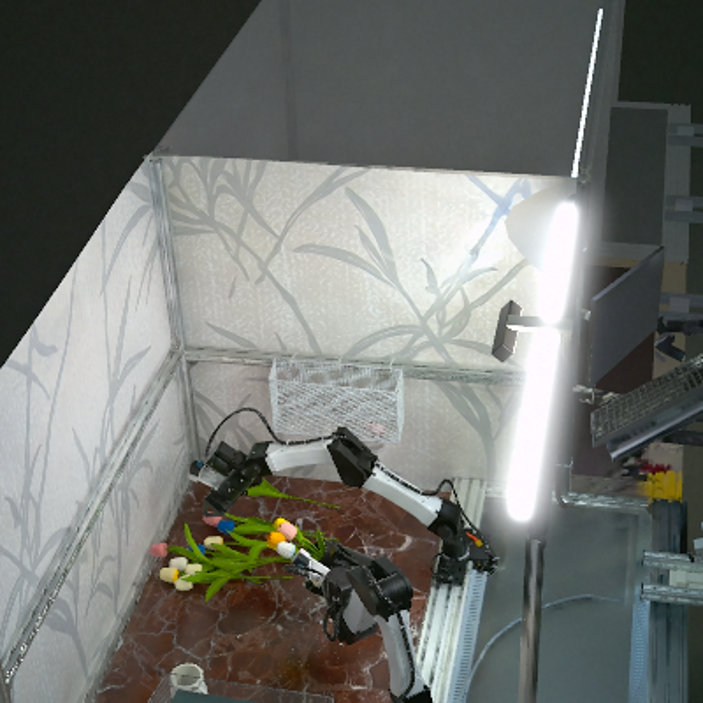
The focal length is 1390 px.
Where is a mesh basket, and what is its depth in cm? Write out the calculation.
Pixel: (275, 408)
Opposite edges: (270, 397), (404, 401)
Apparent size = sqrt((404 - 270)^2 + (401 - 397)^2) = 134 px
True size ≈ 36.1 cm
Distance = focal length * true size / apparent size = 1390 * 36.1 / 134 = 374.5 cm
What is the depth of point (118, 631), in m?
3.365
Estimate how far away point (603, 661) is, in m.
3.208
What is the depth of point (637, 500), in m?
3.660
